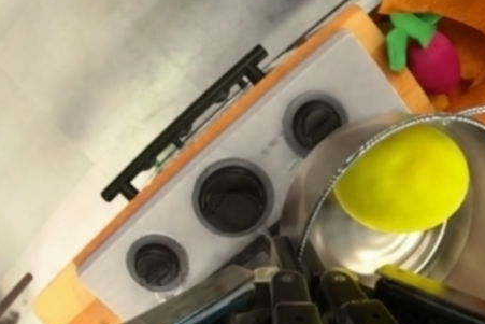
The width across the stove knob at pixel (223, 201) works out to 4.9 centimetres.
The camera is separated from the magenta vegetable toy at pixel (422, 59) by 26.3 centimetres.
The stove knob at pixel (223, 201) lies at roughly 25.1 centimetres from the camera.
